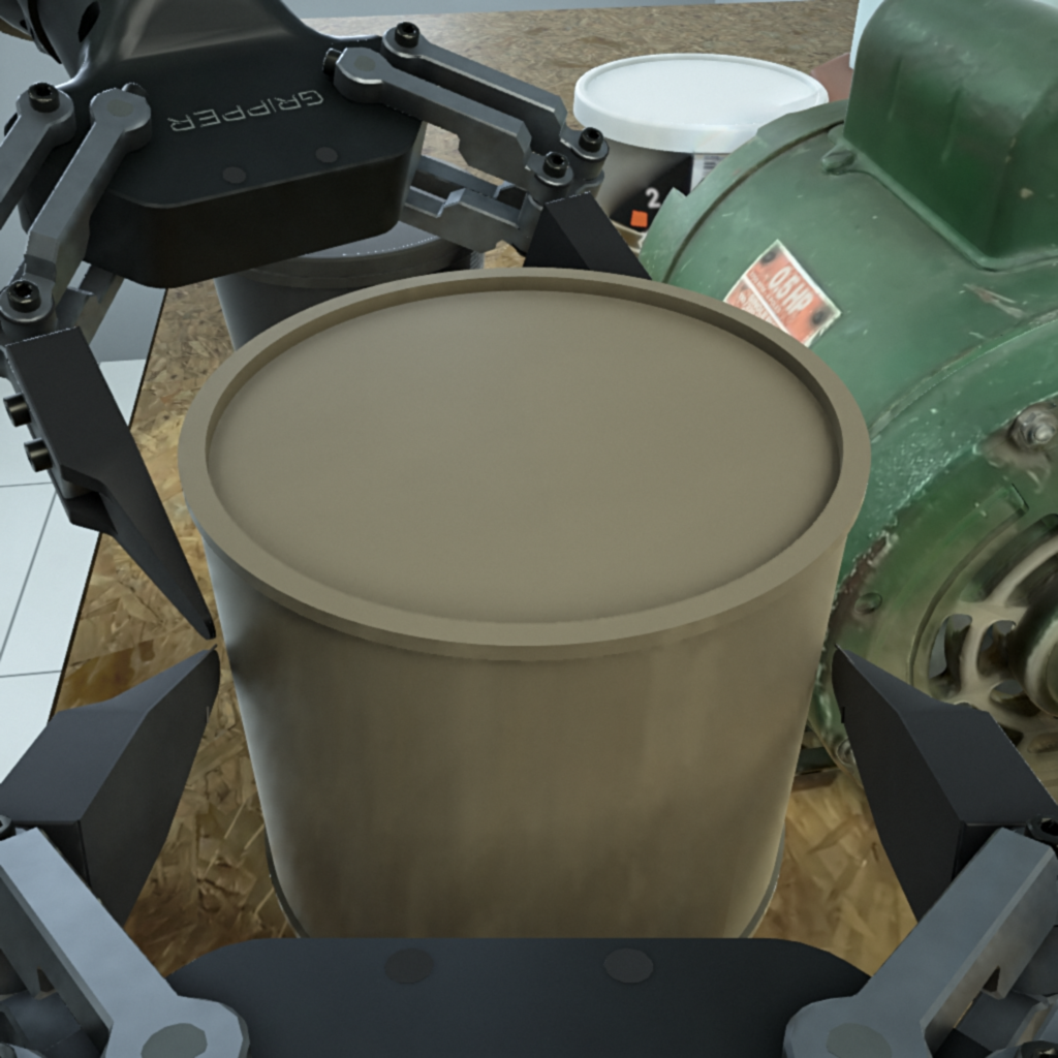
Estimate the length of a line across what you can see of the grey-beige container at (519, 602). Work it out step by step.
Physical span ≈ 8.7 cm
Edges: (216, 602), (832, 602)
Span in the image = 832 - 216 = 616 px
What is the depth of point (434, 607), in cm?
14.6
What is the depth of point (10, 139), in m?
0.206
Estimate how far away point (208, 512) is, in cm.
15.7
